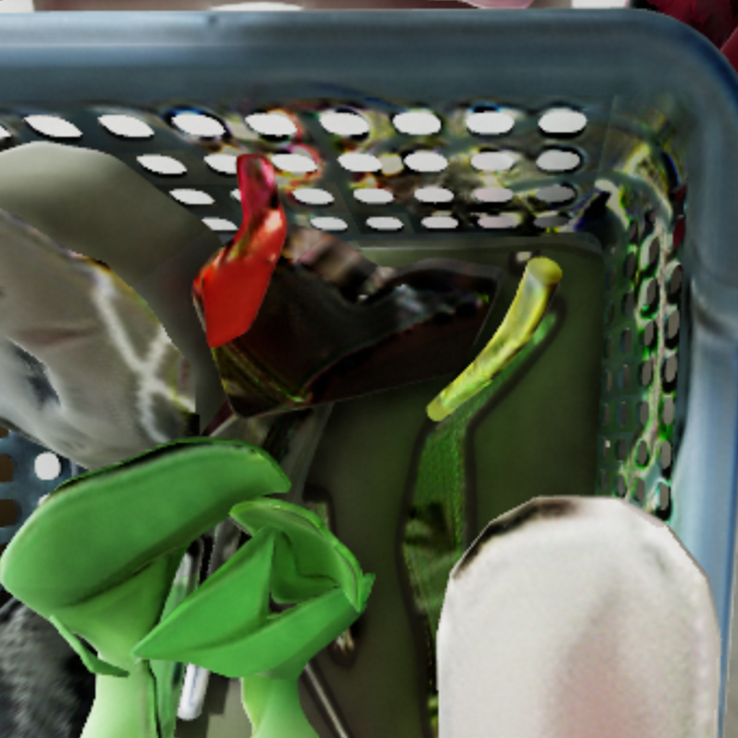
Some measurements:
Under 32 centimetres from the camera, the bright green cloth located at (92,524)? (Y/N)
=> Y
Compute the depth of the point at (231,148) in camera coordinates.
=> Roughly 15.9 centimetres
For this photo, is the point at (415,239) or the point at (278,580) closer to the camera?
=> The point at (278,580)
What depth would a depth sensor at the camera report for the point at (398,289)?
=> Roughly 14.6 centimetres
What's the camera's distance to the point at (294,370)?
=> Roughly 15.3 centimetres
